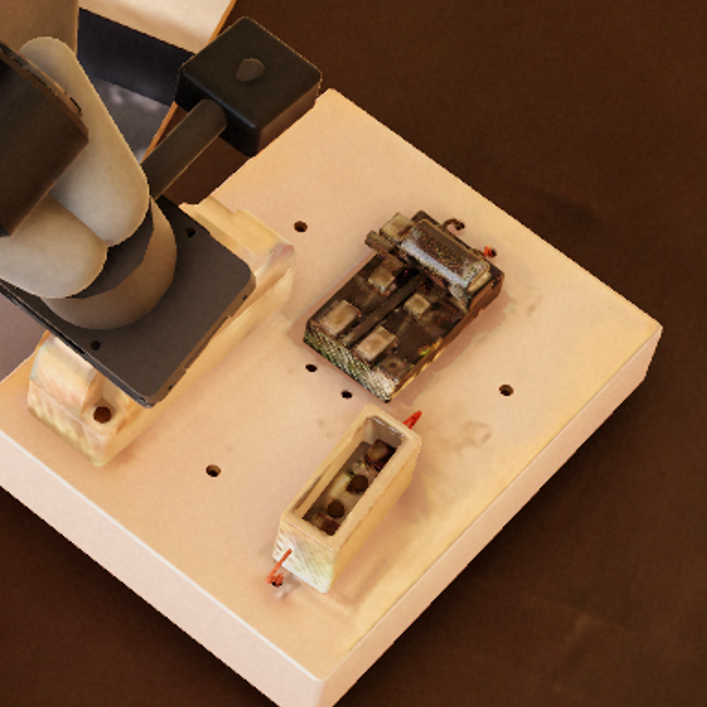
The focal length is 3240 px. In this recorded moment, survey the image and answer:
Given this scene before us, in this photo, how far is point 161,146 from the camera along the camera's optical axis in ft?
4.05

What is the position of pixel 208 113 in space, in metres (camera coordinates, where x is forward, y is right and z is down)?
(1.240, -0.055, -0.092)

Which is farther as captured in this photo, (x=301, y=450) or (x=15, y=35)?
(x=15, y=35)

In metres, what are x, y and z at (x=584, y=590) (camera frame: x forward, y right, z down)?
(1.397, 0.100, 0.102)

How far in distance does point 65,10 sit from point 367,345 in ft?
1.09

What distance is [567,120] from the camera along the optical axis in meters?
1.55

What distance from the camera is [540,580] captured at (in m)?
1.40

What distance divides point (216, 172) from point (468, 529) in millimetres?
257

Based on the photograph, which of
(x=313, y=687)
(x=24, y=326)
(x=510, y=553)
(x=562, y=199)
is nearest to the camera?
(x=313, y=687)

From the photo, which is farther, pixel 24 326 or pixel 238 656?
pixel 24 326

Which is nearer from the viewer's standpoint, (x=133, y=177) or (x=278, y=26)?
(x=133, y=177)

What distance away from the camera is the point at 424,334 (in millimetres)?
1379

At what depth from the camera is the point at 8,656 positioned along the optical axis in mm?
1350

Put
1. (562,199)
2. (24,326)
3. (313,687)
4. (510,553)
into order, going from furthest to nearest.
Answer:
(24,326) → (562,199) → (510,553) → (313,687)

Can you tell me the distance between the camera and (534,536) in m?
1.41

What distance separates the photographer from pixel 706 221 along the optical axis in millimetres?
1526

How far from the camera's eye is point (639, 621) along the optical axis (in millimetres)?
1391

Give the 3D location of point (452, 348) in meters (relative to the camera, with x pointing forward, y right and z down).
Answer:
(1.395, 0.042, -0.002)

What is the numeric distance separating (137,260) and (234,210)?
224 mm

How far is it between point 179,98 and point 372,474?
0.18m

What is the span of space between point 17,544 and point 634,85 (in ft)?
1.31

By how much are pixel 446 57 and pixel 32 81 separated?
0.46 metres

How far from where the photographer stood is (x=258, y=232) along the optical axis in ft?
4.45
